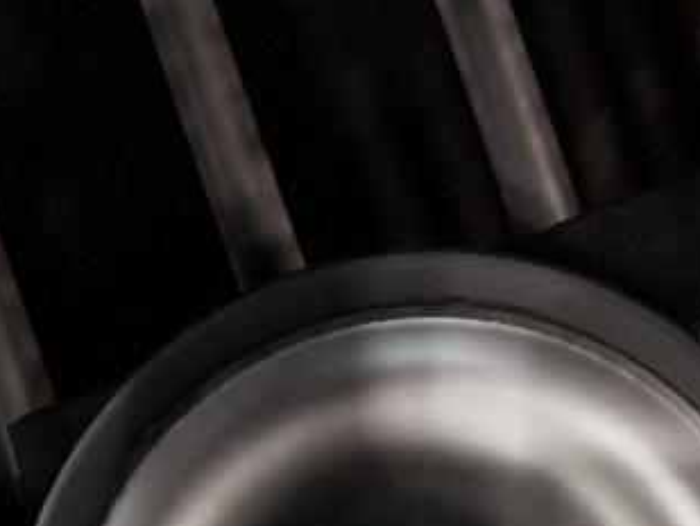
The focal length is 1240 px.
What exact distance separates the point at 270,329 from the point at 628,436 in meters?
0.04

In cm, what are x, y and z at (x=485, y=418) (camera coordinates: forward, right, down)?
(13.0, 1.4, 1.6)

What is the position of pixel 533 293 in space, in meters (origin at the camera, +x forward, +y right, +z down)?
(0.127, 0.019, 0.003)

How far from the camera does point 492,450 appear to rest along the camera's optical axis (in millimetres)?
130

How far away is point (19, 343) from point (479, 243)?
15.7 cm

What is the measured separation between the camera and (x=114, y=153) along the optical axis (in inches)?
11.38

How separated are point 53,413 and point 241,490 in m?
0.03

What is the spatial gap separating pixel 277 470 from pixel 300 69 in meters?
0.17

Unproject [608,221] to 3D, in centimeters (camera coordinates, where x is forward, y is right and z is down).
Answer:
(13.8, 2.9, -0.5)

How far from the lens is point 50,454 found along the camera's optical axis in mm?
141

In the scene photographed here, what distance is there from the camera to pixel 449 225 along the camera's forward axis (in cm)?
28.5

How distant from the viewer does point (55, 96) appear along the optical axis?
290 mm

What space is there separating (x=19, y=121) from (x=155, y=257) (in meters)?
0.04

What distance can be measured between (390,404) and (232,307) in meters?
0.02

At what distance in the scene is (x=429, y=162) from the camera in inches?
11.23

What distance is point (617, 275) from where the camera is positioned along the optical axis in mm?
138

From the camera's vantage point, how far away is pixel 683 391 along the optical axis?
127mm

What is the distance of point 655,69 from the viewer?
283 mm
